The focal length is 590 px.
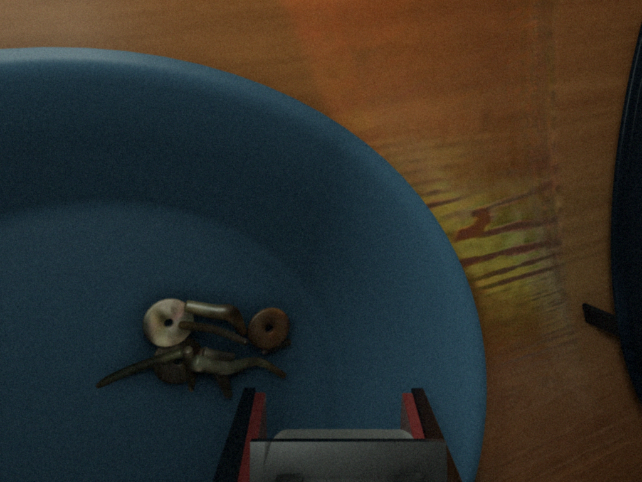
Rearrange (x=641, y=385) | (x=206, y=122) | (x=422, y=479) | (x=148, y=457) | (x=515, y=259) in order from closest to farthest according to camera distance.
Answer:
(x=422, y=479) → (x=206, y=122) → (x=148, y=457) → (x=515, y=259) → (x=641, y=385)

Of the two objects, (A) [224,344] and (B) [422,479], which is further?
(A) [224,344]

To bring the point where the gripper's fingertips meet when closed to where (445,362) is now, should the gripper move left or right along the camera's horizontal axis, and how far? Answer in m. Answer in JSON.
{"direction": "right", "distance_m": 0.048}

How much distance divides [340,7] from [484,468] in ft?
0.847

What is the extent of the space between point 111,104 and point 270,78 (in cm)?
7.3

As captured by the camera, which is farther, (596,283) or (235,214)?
(596,283)

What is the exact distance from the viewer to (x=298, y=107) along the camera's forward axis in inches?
7.10

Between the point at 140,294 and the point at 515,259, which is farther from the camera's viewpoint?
the point at 515,259

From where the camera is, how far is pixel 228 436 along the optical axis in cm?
15.2

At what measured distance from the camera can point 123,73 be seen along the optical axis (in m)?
0.156

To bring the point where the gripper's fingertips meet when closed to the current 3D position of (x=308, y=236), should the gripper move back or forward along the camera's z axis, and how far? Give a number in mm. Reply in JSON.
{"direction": "forward", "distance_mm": 49}

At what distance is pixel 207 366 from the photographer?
218mm

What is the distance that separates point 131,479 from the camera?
0.771 feet

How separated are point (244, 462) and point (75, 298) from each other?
0.099m

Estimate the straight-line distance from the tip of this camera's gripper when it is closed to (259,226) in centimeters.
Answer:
8.1

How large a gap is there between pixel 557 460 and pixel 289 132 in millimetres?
291

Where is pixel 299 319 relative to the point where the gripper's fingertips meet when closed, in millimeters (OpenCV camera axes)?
(-13, -22, 73)

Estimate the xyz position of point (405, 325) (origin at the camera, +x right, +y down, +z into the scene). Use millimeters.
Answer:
(35, 35, 246)

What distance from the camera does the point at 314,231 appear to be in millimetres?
225

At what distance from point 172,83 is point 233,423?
0.094 metres

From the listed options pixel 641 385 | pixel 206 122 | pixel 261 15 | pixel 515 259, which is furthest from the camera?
pixel 641 385

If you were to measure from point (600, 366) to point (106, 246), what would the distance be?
0.297 metres

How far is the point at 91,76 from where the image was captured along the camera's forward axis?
15.3 cm

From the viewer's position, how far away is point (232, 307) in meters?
0.218

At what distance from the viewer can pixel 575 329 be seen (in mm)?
338

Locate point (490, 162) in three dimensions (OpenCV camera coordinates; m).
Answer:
(0.080, -0.037, 0.278)

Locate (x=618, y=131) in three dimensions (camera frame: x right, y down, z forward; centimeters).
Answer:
(15.7, -5.8, 31.1)
